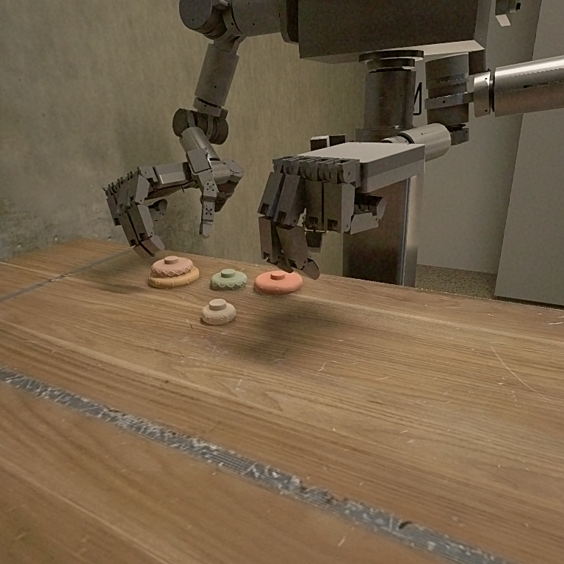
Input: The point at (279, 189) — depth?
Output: 507 mm.
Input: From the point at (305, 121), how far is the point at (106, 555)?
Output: 2147 mm.
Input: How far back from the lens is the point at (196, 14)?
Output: 930 mm.
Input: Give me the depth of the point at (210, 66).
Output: 1056 mm.
